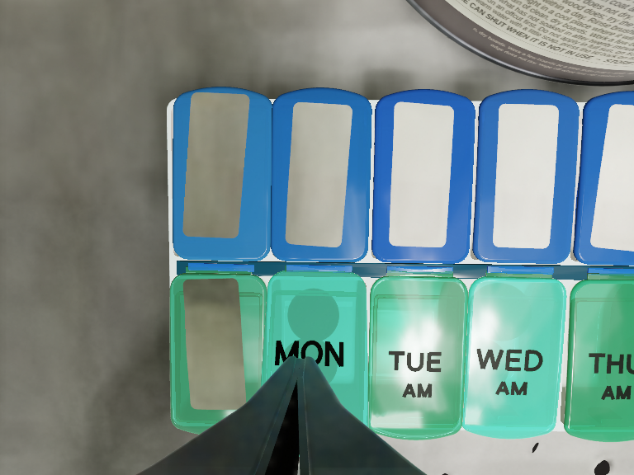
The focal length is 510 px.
Is the spot at (495, 241) nearer than 300 mm to the camera or not? Answer yes or no.
Answer: yes
Is the spot at (177, 52) nearer than 200 mm to the camera or not? Answer yes or no.
Answer: yes
Is the spot at (220, 173) nearer than 250 mm to the camera or not? Answer yes or no.
Answer: yes
Is the spot at (37, 415) nearer than 300 mm to the camera or not? Answer yes or no.
Answer: yes
Is the spot at (187, 171) nearer than 170 mm to the camera or not? Answer yes or no.
Answer: yes
Is the spot at (140, 444) nearer than 200 mm to the camera or not? Answer yes or no.
Answer: yes
Find the depth of the spot at (221, 409). Tell me briefly.
Answer: The camera is 136 mm from the spot at (221, 409).
